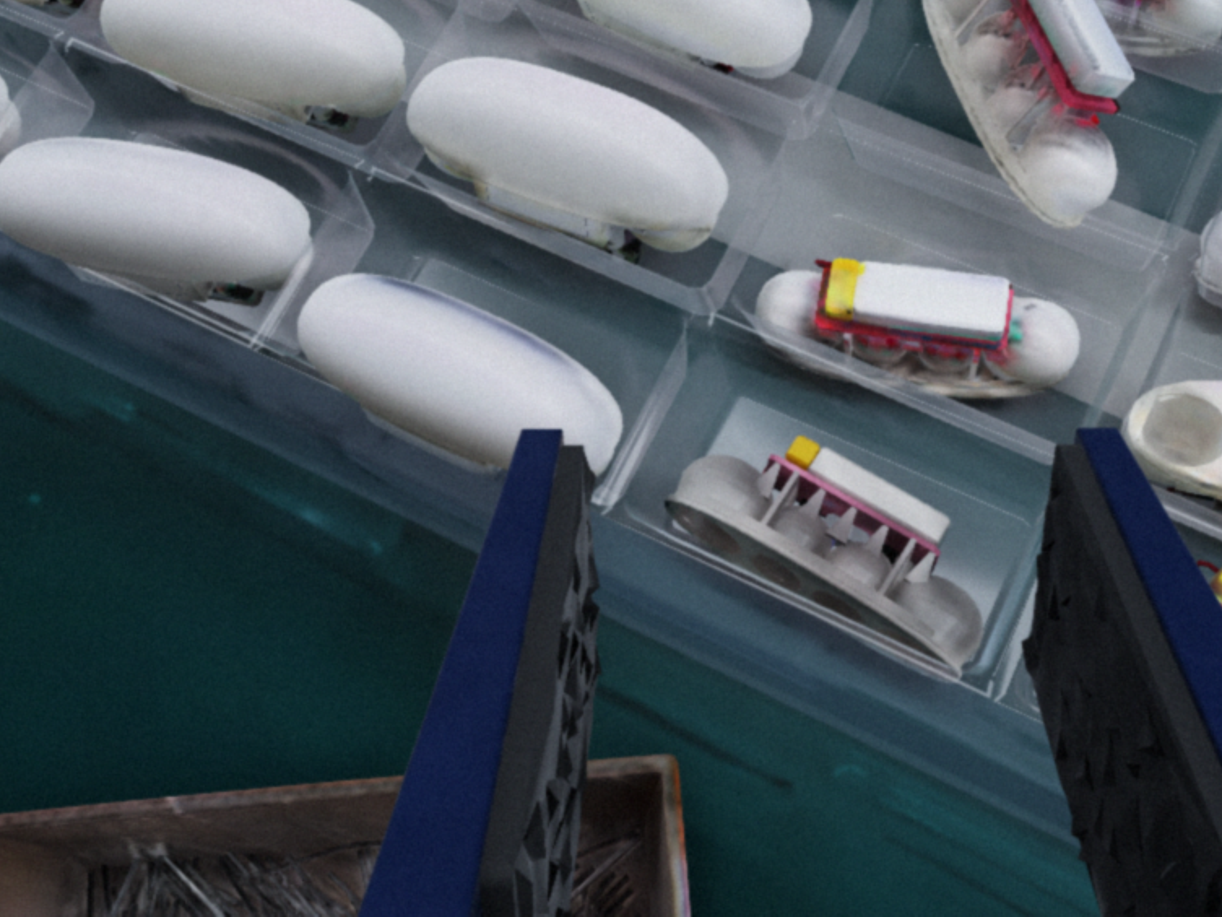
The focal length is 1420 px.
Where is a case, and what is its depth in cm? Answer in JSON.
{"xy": [551, 156], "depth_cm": 25.0}
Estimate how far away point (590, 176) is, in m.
0.249
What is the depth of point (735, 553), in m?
0.254
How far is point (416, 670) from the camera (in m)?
0.272
